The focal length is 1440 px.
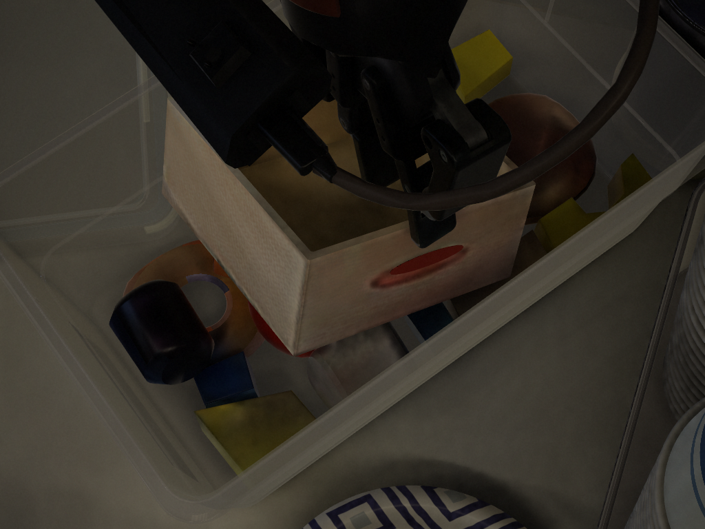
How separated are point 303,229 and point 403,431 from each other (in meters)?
0.116

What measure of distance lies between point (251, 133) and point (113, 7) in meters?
0.088

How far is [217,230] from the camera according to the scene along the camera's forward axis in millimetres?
709

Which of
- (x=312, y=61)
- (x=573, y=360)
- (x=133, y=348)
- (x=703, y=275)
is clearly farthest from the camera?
(x=573, y=360)

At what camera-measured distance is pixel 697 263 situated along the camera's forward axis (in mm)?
622

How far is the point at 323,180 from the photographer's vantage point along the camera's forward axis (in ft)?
2.536

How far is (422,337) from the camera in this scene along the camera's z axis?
0.730 meters

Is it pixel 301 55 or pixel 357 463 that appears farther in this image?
pixel 357 463

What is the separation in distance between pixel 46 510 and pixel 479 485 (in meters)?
0.221

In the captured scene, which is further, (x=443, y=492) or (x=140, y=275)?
(x=140, y=275)

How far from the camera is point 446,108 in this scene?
55.1 cm

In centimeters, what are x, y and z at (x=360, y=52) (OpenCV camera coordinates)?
(0.3, -7.9, 53.7)

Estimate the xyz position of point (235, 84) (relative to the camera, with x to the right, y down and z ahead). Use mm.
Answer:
(-38, -58, 466)

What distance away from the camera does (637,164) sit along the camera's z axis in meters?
0.767

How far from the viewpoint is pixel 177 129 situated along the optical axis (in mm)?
714

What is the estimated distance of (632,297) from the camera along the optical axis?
2.527 feet

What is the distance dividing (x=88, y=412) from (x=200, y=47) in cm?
33.4

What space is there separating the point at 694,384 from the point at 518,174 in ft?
0.989

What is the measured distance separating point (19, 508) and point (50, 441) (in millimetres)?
38

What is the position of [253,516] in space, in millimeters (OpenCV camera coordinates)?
(-50, 127, 731)

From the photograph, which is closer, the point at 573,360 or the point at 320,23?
the point at 320,23

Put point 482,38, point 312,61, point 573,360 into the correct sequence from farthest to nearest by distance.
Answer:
point 482,38 > point 573,360 > point 312,61

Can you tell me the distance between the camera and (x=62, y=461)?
749 millimetres
